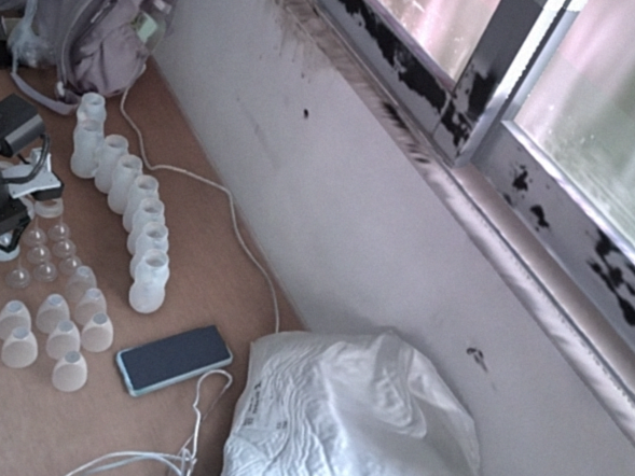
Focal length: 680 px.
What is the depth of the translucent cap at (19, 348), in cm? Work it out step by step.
True span ≈ 6.0 cm
Edge pixels: (19, 326), (19, 368)
Span in pixels = 368 - 326 = 42 px
Depth = focal length · true span / span in pixels = 680 · 6.0 / 42 = 97.1 cm
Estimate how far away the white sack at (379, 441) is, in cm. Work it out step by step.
True span ≈ 34.5 cm
Edge pixels: (236, 404), (479, 467)
Span in pixels = √((479 - 236)² + (467 - 404)²) = 251 px
Depth = focal length · true span / span in pixels = 680 · 34.5 / 251 = 93.5 cm
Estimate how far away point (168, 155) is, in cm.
135.2
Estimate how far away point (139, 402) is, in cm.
95.7
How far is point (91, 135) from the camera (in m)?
1.173
